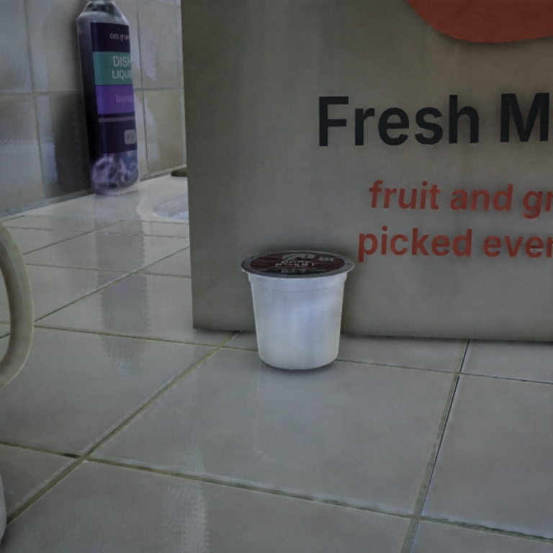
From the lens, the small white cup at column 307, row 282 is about 30 centimetres away.
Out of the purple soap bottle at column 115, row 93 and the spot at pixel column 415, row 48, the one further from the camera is the purple soap bottle at column 115, row 93.
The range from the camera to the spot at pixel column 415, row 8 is 32 centimetres.
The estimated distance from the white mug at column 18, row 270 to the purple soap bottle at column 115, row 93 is 60 centimetres.
